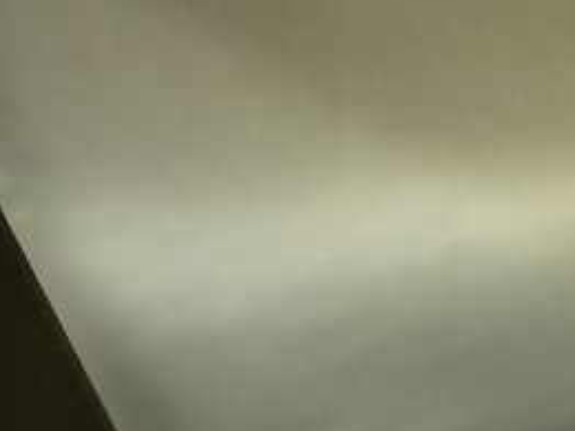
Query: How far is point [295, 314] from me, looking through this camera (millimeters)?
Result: The depth is 155 mm.
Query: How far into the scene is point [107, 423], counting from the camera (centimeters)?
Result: Somewhere near 13.8 cm.
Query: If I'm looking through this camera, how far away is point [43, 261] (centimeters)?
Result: Estimated at 14.6 cm.
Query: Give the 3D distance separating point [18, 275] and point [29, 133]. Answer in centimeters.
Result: Straight line: 1.7 cm.
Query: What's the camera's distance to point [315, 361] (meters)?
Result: 0.152 m or so.
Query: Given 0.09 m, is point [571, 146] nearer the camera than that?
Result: No
